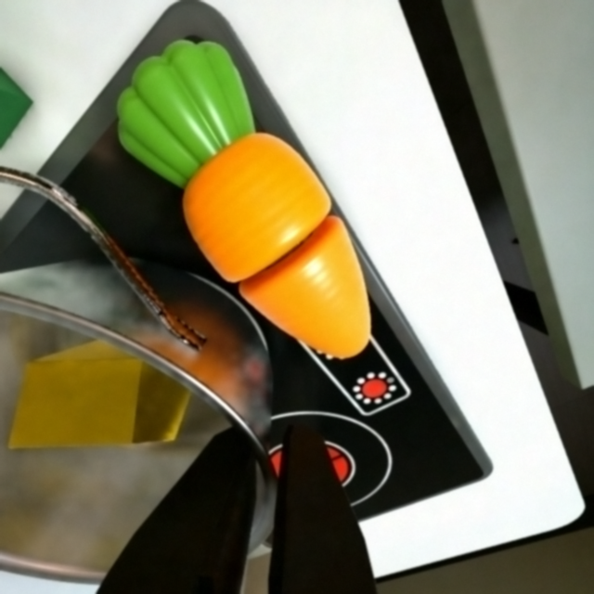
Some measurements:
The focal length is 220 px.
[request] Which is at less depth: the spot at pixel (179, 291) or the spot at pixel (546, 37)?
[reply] In the depth comparison of the spot at pixel (179, 291) and the spot at pixel (546, 37), the closer one is the spot at pixel (179, 291).
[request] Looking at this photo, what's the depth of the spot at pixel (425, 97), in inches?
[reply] The camera's distance to the spot at pixel (425, 97) comes out to 2.7 in.
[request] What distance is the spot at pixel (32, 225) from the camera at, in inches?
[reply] The camera is separated from the spot at pixel (32, 225) by 3.2 in.
